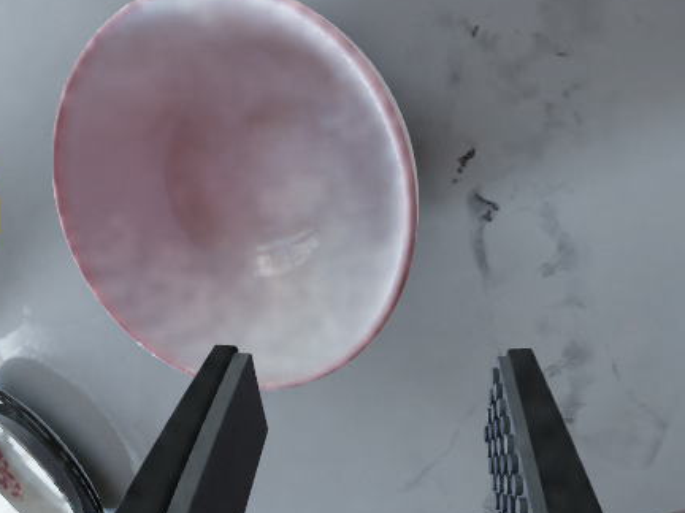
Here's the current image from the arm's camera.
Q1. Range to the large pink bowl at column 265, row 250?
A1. 24.8 cm

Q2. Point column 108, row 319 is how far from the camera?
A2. 33.2 cm

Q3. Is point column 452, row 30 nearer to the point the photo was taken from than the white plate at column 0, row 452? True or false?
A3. true

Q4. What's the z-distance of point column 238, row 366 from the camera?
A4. 8.8 cm

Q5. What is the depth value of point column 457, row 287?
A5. 24.5 cm

